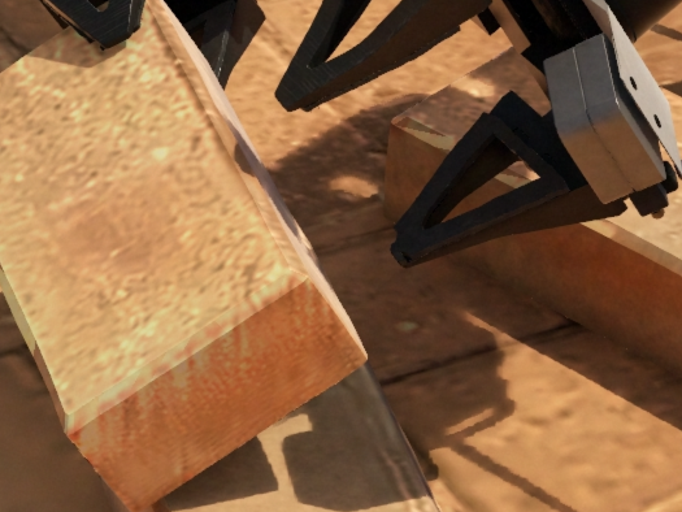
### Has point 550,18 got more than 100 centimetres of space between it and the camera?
Yes.

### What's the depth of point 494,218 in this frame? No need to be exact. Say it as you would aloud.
One hundred forty centimetres.

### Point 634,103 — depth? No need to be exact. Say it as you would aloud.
One hundred thirty-three centimetres.

